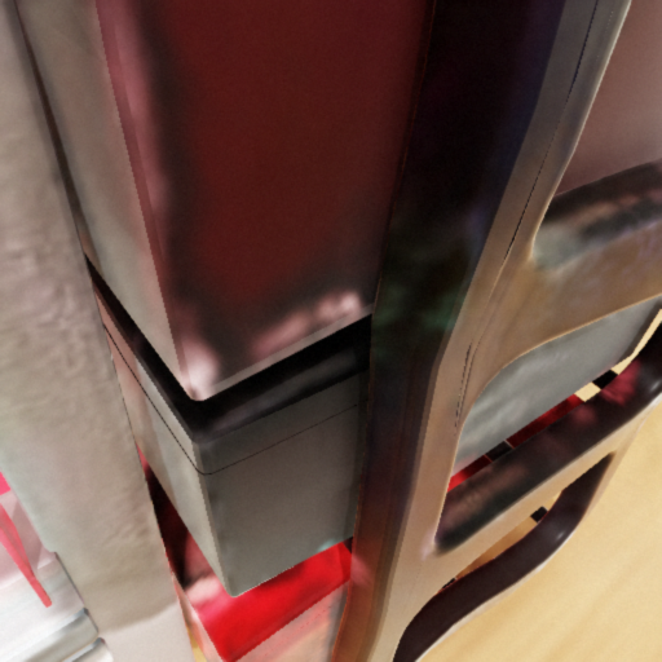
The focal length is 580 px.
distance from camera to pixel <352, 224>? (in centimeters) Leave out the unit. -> 11.9
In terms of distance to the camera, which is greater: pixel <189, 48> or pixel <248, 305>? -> pixel <248, 305>
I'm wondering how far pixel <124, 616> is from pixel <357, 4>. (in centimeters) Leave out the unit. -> 22.8
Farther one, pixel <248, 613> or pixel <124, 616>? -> pixel <248, 613>
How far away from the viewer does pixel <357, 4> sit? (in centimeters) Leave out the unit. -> 8.9
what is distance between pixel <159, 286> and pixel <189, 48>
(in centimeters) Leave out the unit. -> 3.9
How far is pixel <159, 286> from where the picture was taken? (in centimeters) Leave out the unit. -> 9.9
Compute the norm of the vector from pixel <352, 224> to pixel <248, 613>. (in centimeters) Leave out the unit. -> 21.0
